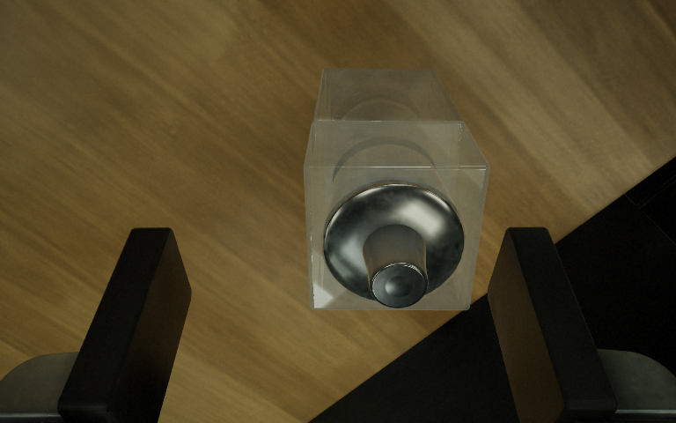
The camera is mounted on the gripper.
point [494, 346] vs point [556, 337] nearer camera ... point [556, 337]
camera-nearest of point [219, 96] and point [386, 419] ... point [219, 96]
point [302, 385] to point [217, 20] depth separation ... 78 millimetres
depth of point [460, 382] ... 1239 millimetres
